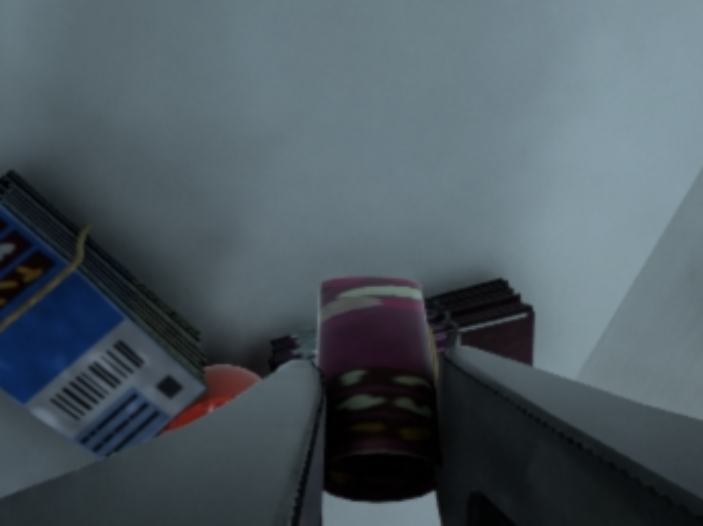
How far back from the lens is the small magenta wrapper at (365, 441)? Reply in plain English.
Maybe 7.1 centimeters.
Which is nearer to us in this shot, point (456, 518) or point (431, 66)? Reply in plain English.
Point (456, 518), it seems.
Depth to point (156, 490), please. Reply in plain English.
The depth is 3.0 centimeters.
Range to point (611, 41)? Reply in plain English.
I'd estimate 13.7 centimeters.
